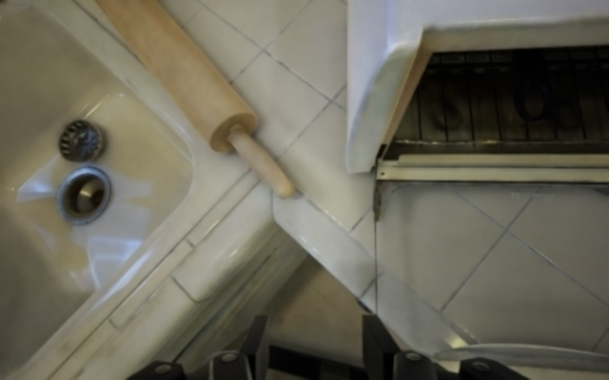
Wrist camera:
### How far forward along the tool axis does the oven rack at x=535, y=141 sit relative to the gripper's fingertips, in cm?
7.9 centimetres.

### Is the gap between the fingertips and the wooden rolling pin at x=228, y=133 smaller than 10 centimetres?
No.

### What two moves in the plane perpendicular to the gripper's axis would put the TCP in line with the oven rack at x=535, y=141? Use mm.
Right by 175 millimetres, then up by 115 millimetres.

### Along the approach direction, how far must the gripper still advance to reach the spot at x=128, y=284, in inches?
6.9 inches.

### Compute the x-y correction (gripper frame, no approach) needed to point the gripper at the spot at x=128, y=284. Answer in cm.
Left by 19.4 centimetres, then down by 1.8 centimetres.

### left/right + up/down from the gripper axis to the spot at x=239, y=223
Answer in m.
Left by 0.076 metres, then up by 0.047 metres.

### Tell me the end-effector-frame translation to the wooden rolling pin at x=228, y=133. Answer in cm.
Left by 8.3 centimetres, then up by 14.1 centimetres, then forward by 15.0 centimetres.

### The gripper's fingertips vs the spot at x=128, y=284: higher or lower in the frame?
Lower.

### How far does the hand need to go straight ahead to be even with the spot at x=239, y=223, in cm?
17.2 centimetres.

